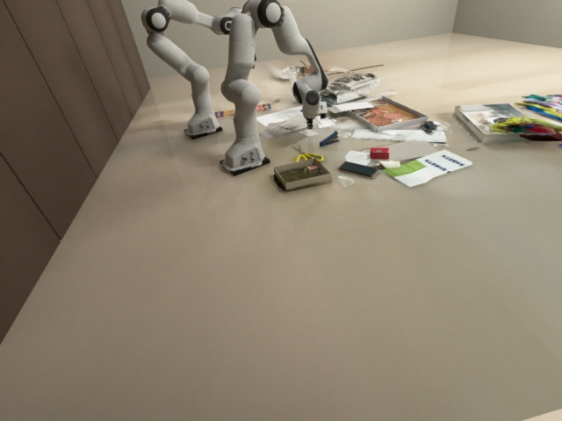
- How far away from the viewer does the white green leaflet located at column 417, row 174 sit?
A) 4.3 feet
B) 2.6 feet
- A)
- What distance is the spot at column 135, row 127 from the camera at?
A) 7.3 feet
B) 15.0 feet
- A)
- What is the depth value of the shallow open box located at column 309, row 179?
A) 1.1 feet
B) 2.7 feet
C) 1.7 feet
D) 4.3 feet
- D)
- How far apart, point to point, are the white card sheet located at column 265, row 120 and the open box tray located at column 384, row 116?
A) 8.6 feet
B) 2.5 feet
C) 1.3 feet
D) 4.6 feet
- B)
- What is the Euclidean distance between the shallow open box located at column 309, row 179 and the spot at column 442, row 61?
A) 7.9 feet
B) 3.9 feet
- A)
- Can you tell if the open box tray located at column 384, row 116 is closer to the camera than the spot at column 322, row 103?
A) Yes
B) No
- B)
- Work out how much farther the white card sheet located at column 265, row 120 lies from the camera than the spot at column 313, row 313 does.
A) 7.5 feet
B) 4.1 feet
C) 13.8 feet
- B)
